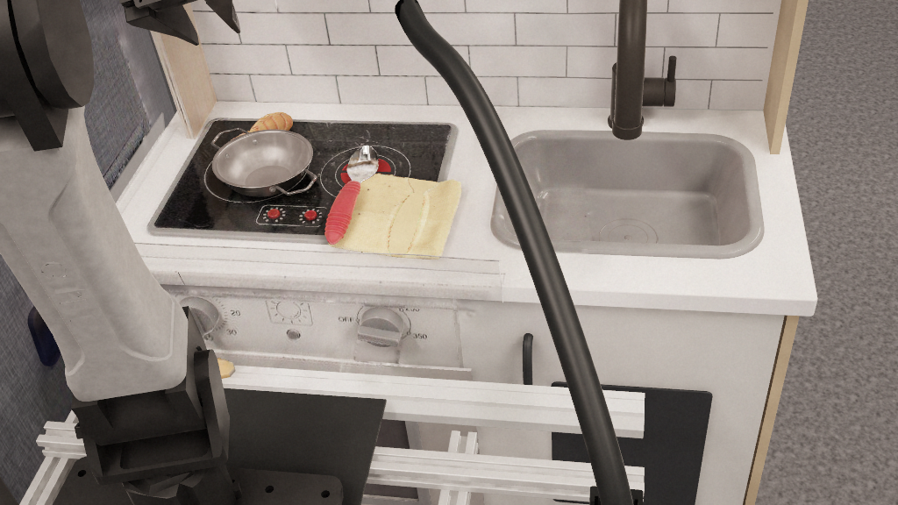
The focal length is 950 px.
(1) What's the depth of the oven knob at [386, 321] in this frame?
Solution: 34.2 inches
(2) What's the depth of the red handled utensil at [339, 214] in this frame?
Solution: 34.7 inches
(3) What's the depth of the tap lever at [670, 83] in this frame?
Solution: 37.2 inches
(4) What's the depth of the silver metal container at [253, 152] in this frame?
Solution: 38.5 inches
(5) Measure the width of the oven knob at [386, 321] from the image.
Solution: 1.6 inches
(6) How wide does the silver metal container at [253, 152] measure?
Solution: 3.9 inches
